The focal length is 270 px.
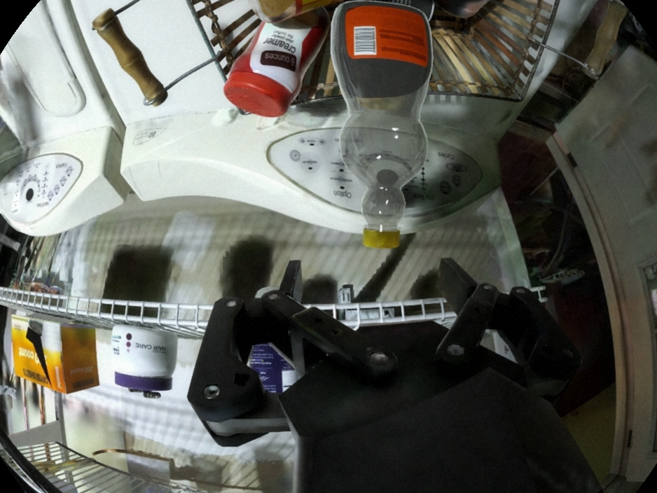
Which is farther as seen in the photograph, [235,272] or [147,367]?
[235,272]

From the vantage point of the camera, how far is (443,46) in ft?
0.759

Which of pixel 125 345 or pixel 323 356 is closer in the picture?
pixel 323 356

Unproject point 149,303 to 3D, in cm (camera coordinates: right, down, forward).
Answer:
(-21.0, 6.5, 25.9)

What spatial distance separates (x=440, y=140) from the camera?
391mm

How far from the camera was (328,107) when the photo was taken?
36.7 centimetres

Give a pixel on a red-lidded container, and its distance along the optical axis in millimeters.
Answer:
[275, 58], 182 millimeters

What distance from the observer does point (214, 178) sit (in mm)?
389

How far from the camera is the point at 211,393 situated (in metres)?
0.063

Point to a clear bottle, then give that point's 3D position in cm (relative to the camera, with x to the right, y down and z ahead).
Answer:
(396, 78), at (5.8, -14.4, 19.2)

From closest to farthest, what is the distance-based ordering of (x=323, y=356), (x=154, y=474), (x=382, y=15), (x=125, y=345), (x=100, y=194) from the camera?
(x=323, y=356) < (x=382, y=15) < (x=125, y=345) < (x=100, y=194) < (x=154, y=474)

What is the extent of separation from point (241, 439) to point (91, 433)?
84.3 cm

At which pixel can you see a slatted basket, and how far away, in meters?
(527, 39), 0.159 meters

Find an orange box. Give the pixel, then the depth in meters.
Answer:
(43, 336), 0.247 meters

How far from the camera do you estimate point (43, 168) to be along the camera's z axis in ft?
0.951

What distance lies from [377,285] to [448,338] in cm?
56.3

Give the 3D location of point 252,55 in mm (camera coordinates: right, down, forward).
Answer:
(-64, -161, 179)

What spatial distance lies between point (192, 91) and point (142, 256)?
0.510 m

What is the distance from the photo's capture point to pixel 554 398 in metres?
0.067

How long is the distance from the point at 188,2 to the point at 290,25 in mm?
94

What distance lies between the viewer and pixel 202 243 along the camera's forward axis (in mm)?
646

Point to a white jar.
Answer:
(129, 343)
